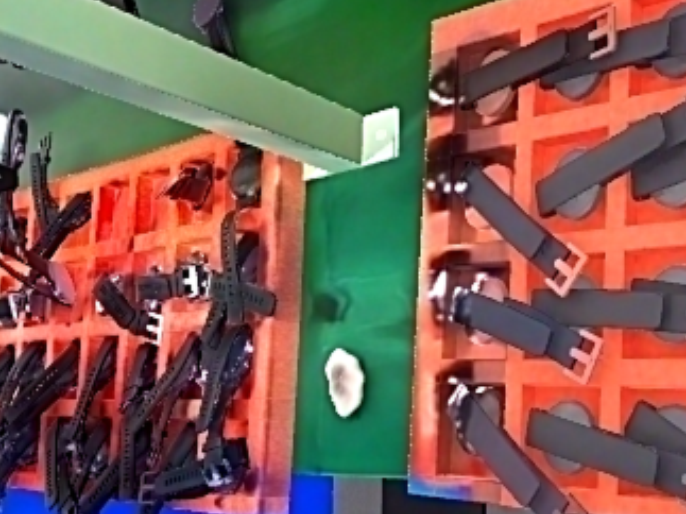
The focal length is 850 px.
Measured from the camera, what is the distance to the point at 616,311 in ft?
1.49

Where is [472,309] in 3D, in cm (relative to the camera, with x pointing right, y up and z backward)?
(8.5, -3.4, -54.1)

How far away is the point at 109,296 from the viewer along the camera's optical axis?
2.785 ft

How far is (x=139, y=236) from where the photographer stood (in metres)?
0.85

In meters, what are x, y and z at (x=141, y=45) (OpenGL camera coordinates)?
(-0.118, 0.127, -0.560)

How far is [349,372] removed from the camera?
0.64m

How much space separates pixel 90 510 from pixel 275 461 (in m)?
0.23

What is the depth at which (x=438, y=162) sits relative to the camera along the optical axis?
1.923 ft

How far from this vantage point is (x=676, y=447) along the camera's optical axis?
0.42m

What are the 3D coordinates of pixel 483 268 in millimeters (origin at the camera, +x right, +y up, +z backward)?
(95, -8, -561)

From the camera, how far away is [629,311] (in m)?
0.45

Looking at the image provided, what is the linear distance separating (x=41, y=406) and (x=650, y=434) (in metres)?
0.67

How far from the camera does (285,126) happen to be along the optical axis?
2.072 feet

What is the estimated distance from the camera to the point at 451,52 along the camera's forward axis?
59.5 centimetres

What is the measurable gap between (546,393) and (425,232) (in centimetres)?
14.4
